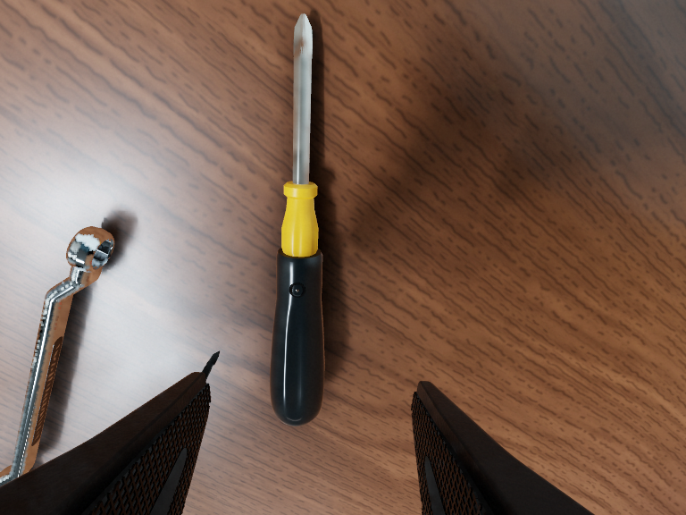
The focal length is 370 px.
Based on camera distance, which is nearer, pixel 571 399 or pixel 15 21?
pixel 15 21

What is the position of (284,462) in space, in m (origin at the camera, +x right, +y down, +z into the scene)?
(-0.030, 0.106, 0.191)

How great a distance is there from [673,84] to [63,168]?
0.213 m

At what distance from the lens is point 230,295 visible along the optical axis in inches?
6.03

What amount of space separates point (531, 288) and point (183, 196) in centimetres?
14.4

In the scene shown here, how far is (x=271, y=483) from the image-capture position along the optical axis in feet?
0.647

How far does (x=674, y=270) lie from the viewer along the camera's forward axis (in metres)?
0.154

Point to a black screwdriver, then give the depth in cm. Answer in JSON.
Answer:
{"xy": [296, 280], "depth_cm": 13.2}

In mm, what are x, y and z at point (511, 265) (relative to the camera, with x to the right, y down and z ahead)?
(68, 3, 151)

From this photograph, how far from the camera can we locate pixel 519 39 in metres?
0.120

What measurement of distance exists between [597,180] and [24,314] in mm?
233

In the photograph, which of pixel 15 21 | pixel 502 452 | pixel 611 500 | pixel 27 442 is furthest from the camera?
pixel 611 500

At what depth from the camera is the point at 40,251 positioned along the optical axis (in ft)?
0.471

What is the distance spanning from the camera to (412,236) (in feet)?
0.477

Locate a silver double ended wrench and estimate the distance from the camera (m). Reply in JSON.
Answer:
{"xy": [54, 319], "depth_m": 0.140}

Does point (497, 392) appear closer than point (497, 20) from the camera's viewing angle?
No

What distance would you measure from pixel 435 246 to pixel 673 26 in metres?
0.103

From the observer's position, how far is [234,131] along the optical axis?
12.9 cm

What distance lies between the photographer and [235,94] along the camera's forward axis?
124 mm
